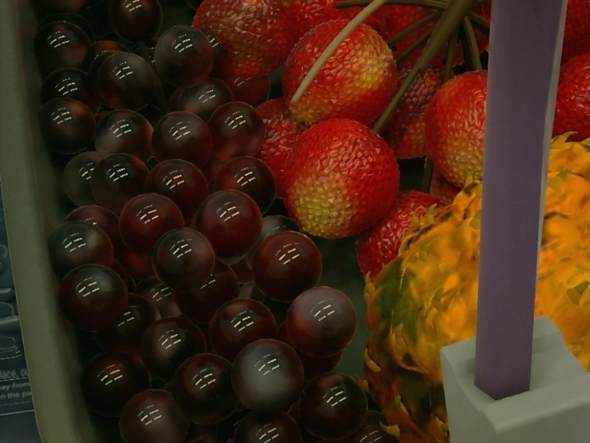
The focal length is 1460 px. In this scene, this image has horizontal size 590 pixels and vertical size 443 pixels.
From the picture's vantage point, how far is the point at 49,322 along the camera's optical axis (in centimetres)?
40.9

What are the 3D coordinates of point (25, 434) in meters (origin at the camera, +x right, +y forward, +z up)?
(-0.085, 0.460, -0.067)

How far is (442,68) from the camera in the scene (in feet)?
1.609

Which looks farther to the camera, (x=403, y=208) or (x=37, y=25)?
(x=37, y=25)

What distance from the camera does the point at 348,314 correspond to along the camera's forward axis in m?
0.401

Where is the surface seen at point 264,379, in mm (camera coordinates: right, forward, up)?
(-8, 393, -42)

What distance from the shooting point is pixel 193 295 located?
42.9 cm

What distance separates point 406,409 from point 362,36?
13.4 cm

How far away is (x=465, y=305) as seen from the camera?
0.385 metres

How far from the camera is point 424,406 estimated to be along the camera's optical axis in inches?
15.50

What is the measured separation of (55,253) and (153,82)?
8.8 cm

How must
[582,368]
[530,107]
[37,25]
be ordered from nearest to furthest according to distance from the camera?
[530,107] → [582,368] → [37,25]

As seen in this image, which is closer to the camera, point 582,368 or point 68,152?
point 582,368

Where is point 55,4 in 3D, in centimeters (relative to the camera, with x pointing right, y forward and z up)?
(-8.9, 54.4, 8.1)

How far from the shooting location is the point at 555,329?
180mm

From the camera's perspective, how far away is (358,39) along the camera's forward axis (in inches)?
18.53

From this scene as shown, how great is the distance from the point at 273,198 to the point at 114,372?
7.9 cm

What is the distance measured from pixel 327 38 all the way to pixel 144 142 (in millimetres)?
70

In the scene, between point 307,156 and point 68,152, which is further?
point 68,152

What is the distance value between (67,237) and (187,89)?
0.271 feet

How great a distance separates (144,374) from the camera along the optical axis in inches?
17.40

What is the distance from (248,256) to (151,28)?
112mm

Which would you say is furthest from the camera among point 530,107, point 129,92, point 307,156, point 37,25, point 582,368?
point 37,25
